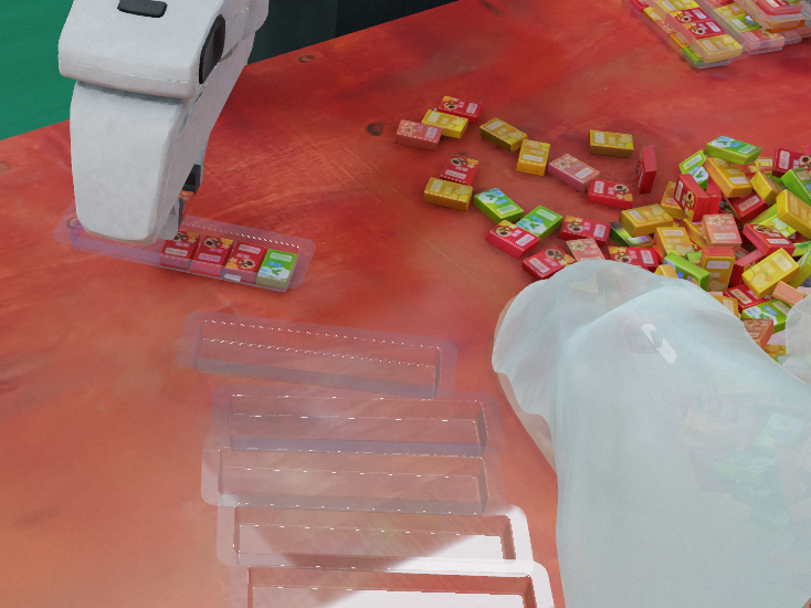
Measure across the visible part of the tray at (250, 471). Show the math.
Actual span ≈ 13.8 cm
Edges: (201, 470), (503, 481)
Apparent span = sqrt((503 - 201)^2 + (481 - 470)^2) = 302 px
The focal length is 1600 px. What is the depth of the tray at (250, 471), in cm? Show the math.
Depth = focal length * actual span / apparent span = 1600 * 13.8 / 302 = 73.1 cm
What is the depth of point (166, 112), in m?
0.71
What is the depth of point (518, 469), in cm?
75.4
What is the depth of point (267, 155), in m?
0.94
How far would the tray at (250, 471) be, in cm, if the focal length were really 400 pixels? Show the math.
Depth = focal length * actual span / apparent span = 400 * 13.8 / 302 = 18.3 cm
